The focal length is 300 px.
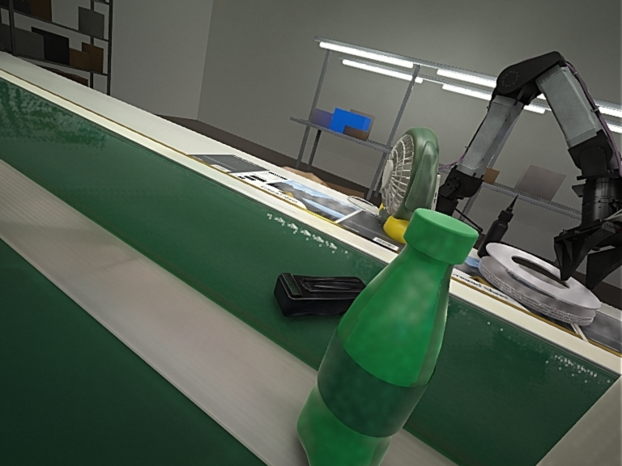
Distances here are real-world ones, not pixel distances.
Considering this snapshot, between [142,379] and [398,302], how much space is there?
0.186 m

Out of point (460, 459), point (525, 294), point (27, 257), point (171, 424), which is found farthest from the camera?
point (525, 294)

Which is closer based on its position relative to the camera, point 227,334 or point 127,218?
point 227,334

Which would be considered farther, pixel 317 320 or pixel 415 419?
pixel 317 320

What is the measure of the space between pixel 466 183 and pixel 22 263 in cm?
86.1

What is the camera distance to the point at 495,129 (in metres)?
0.742

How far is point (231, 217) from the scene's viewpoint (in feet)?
1.664

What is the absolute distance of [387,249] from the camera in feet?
1.865

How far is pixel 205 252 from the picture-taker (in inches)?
15.11

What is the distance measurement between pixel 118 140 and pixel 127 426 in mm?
734

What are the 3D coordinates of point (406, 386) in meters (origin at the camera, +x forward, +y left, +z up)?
(0.144, -0.046, -0.074)

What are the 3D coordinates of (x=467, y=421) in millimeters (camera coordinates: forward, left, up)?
(260, -136, -164)

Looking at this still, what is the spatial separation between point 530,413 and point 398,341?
10.34 inches

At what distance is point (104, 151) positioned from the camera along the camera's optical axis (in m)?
0.622

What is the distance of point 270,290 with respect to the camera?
35.1 centimetres

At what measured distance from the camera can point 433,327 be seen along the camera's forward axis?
14.0cm

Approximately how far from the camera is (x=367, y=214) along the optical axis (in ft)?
2.467
